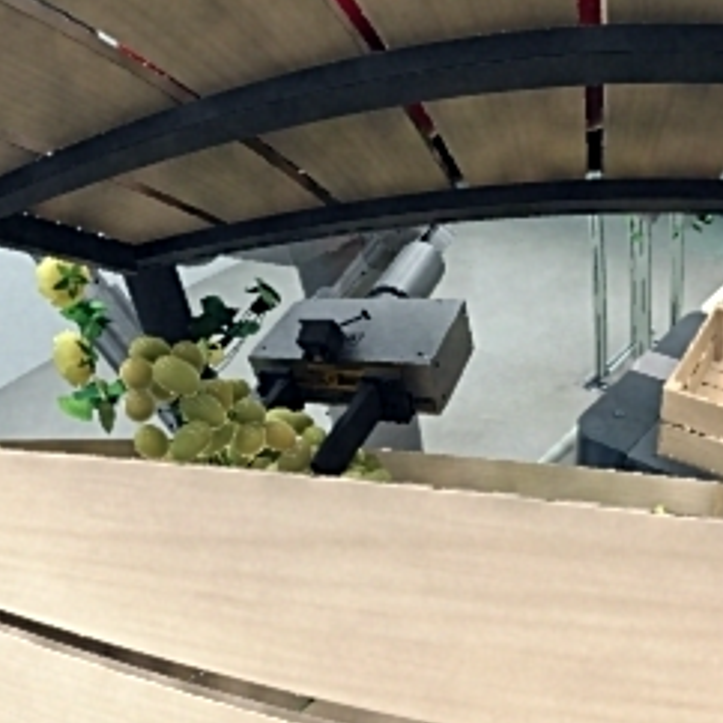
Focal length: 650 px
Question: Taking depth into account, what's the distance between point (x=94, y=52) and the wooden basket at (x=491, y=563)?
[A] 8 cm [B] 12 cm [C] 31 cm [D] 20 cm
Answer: D

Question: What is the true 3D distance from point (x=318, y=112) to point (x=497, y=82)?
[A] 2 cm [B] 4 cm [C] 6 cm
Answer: C

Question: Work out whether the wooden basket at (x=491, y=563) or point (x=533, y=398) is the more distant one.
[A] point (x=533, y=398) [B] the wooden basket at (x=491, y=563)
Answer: A

